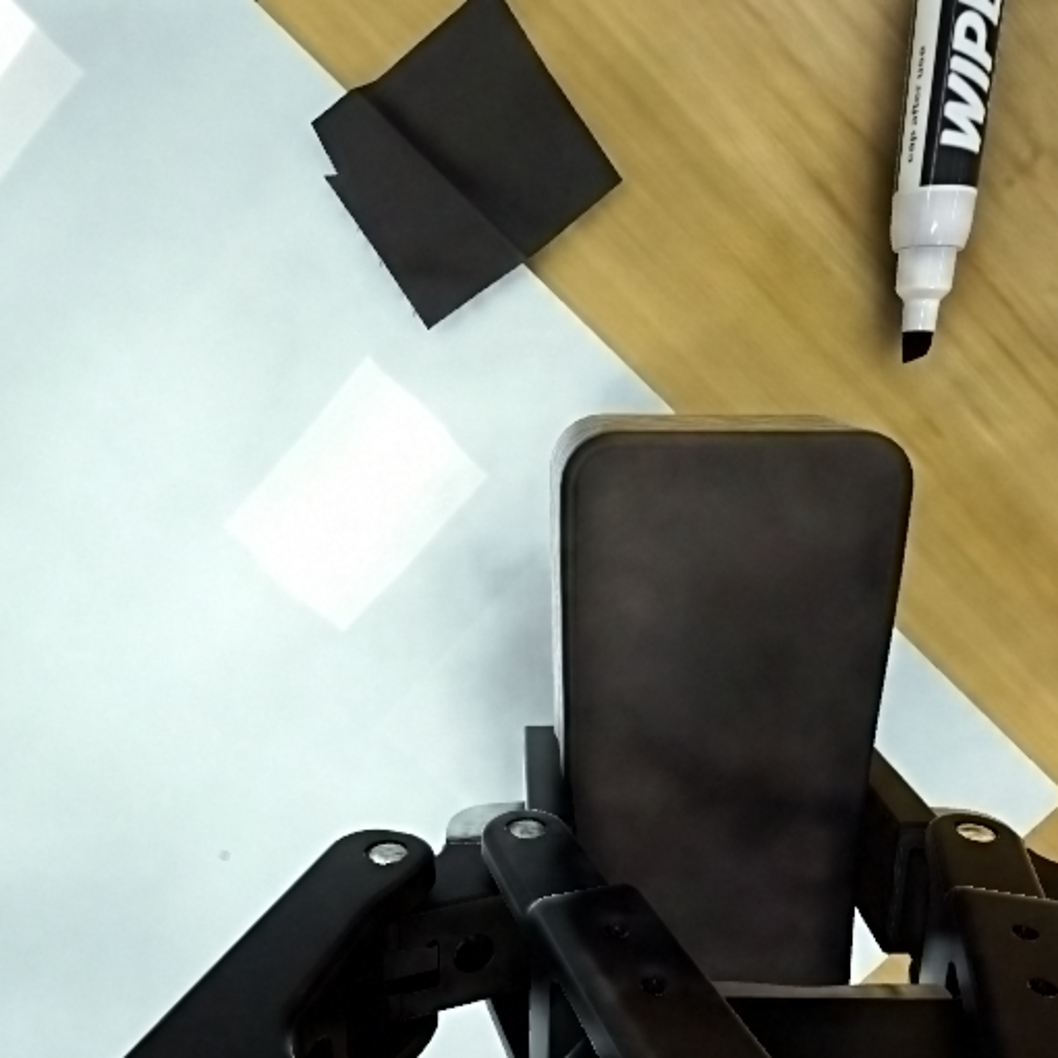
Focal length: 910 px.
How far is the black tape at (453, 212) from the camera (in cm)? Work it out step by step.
Actual size: about 5.2 cm
Edge pixels: (358, 226), (559, 89)
Size in the image = sqrt((559 - 358)^2 + (226 - 89)^2) = 243 px
Depth = focal length * actual size / size in the image = 910 * 5.2 / 243 = 19.5 cm
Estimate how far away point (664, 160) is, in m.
0.20
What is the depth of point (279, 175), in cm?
19.6
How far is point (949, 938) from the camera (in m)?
0.10
